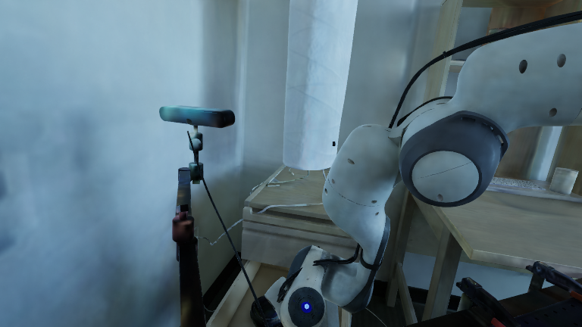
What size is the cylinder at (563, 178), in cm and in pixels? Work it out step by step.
Real span: about 9.8 cm
Endpoints: (559, 193), (567, 168)
Span in the image = sqrt((567 - 559)^2 + (193 - 168)^2) = 26 px
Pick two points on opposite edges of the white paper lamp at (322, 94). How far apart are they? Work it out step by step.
Real span: about 22.1 cm
Endpoints: (285, 90), (344, 97)
Span in the image = sqrt((344 - 285)^2 + (97 - 90)^2) = 59 px
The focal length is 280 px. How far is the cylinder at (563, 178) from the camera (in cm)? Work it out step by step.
Depth = focal length * real span / span in the image = 280 * 9.8 / 26 = 105.5 cm
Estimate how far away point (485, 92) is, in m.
0.32
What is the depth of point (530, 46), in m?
0.29
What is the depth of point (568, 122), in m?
0.30
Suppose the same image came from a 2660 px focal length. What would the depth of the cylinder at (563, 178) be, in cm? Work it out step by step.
Depth = focal length * real span / span in the image = 2660 * 9.8 / 26 = 1002.6 cm
